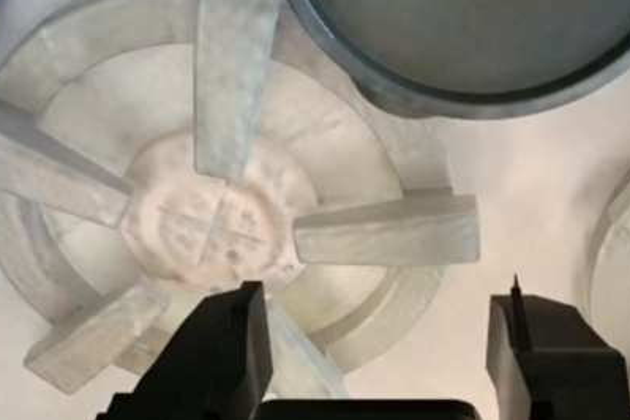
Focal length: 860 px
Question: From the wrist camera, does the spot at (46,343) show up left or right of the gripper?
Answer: Left

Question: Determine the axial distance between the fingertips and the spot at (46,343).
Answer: 5.0 centimetres

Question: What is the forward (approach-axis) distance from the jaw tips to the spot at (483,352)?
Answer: 7.4 centimetres

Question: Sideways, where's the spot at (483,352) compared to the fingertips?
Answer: 2.9 centimetres to the right

